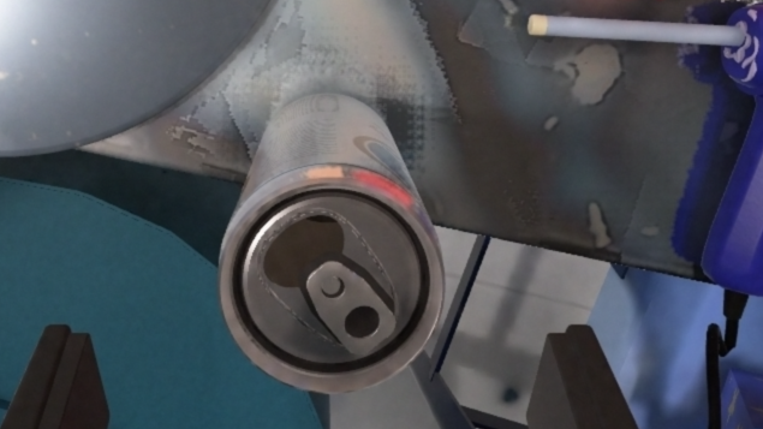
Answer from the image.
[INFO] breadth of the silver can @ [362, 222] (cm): 5.1
